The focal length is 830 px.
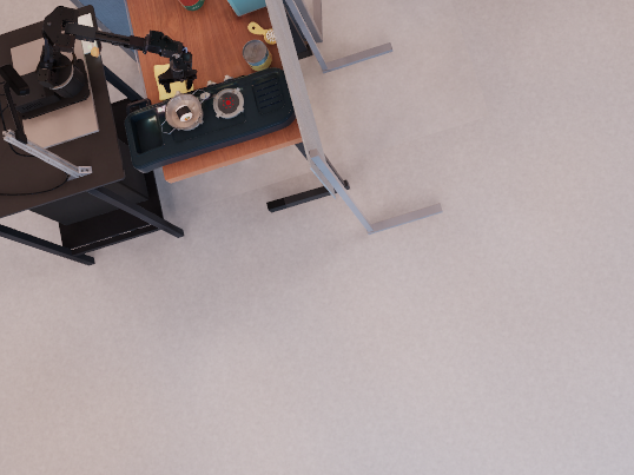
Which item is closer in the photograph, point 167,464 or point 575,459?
point 575,459

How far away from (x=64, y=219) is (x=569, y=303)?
1.66m

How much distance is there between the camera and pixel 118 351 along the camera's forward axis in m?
2.90

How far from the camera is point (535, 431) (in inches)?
100.86

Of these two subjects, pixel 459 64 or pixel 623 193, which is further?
pixel 459 64

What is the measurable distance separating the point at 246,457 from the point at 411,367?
608 millimetres

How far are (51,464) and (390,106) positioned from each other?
5.449 ft

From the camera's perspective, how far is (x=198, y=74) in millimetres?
2237

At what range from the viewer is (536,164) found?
106.94 inches

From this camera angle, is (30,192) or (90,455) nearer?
(30,192)

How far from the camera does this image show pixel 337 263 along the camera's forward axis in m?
2.80

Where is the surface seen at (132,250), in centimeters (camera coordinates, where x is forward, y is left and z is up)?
(296.3, 64.3, -4.4)

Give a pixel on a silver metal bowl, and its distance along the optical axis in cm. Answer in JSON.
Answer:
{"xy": [172, 106], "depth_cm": 216.6}

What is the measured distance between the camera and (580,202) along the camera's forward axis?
2.66 m

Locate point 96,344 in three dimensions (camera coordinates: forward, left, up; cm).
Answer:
(292.4, 75.4, -36.5)

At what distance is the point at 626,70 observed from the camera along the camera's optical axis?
271.2 cm

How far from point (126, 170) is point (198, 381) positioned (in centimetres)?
73.7

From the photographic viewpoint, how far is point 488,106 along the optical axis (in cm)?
278.9
